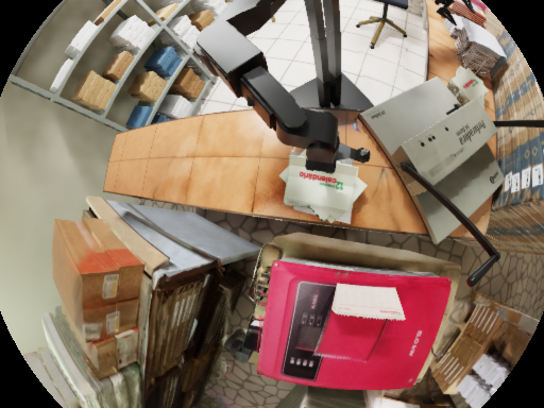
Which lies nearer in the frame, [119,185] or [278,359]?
[278,359]

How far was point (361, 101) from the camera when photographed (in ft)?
4.296

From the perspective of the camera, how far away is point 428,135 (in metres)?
0.415

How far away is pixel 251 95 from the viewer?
32.8 cm

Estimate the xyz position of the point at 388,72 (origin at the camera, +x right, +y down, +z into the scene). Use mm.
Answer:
(1170, -1320, 1486)

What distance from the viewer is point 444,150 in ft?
1.307

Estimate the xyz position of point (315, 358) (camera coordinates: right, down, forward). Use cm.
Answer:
(14.9, 53.4, 54.2)

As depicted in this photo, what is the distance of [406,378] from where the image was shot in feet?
1.388

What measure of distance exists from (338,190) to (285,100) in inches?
13.24

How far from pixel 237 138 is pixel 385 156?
21.11 inches

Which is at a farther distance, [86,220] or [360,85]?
[360,85]

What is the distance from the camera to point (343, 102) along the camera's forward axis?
4.419 feet

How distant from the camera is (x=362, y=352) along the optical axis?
49.9 cm

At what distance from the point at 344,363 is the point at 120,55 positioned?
231.1cm

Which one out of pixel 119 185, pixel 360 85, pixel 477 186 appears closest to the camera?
pixel 477 186

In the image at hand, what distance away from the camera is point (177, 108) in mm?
1758

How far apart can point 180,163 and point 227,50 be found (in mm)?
605
